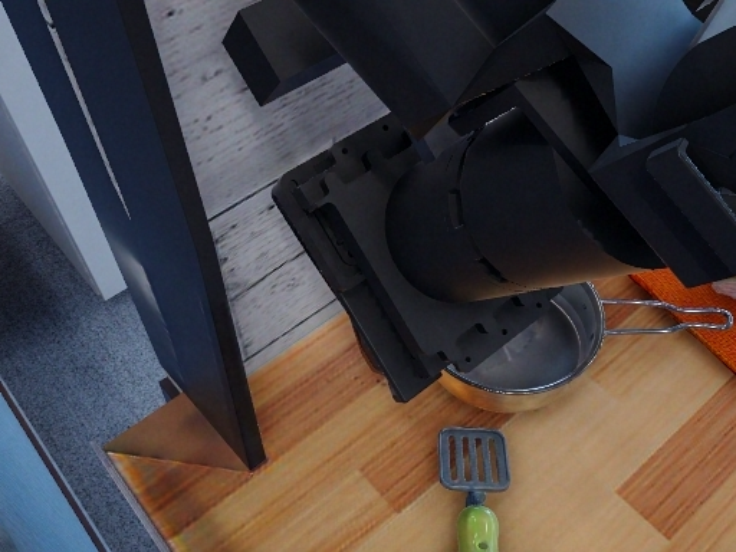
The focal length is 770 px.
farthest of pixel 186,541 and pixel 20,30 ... Pixel 186,541
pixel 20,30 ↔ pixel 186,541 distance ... 23.4 centimeters
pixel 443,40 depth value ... 18.4 centimeters
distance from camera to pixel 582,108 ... 18.8 centimeters
